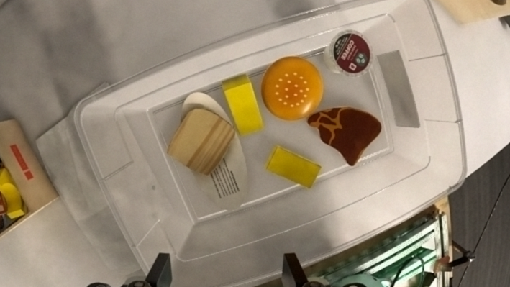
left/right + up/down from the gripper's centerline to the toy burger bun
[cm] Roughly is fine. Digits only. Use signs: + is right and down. (8, -12)
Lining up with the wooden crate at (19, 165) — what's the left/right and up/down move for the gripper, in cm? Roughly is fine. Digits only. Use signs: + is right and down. (-27, -3)
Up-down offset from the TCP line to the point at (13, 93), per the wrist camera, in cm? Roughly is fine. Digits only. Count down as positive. -13
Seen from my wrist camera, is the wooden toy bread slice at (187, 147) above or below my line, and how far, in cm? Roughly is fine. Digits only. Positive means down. -6
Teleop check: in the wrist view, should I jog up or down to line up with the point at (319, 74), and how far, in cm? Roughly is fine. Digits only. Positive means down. -14
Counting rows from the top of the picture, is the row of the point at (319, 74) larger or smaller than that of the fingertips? smaller
